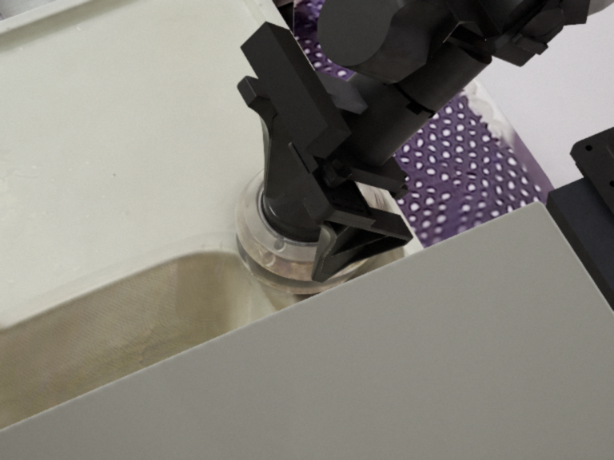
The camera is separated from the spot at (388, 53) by 1.28m.
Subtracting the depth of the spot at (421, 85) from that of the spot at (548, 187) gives 1.55m.
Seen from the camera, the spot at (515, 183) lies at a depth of 2.90m.
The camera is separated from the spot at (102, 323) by 1.72m.
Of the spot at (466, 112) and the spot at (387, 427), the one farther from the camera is the spot at (466, 112).
